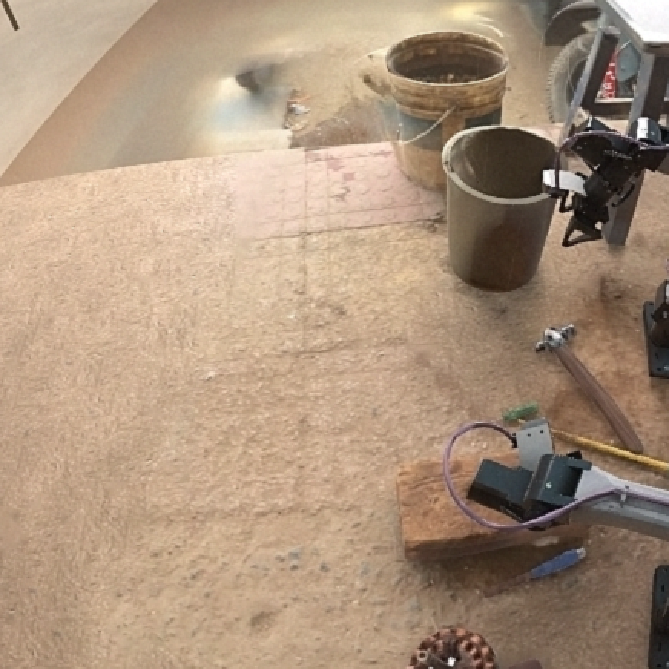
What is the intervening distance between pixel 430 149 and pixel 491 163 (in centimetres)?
19.2

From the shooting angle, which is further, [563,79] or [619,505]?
[563,79]

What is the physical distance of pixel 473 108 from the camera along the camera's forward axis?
1.392 m

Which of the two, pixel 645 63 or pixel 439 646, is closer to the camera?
pixel 439 646

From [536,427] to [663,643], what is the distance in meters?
0.497

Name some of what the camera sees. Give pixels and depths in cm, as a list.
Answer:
- grimy grey-brown bucket [487,214]: 122.1 cm

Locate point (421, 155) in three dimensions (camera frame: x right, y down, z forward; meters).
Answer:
(0.238, -0.486, 1.559)

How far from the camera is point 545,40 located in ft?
6.491

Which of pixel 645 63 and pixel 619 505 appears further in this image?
pixel 645 63

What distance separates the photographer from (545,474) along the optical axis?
68.0 centimetres

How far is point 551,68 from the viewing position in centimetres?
205.4

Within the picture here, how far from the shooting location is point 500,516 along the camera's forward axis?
968 mm

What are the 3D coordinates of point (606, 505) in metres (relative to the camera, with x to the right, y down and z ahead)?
(0.320, 0.199, 0.627)

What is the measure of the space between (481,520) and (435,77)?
136.8cm

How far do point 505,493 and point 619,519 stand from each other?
156 millimetres

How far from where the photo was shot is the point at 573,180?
99.6 cm

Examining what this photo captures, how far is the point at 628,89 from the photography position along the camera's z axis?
6.151ft

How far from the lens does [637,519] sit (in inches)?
23.84
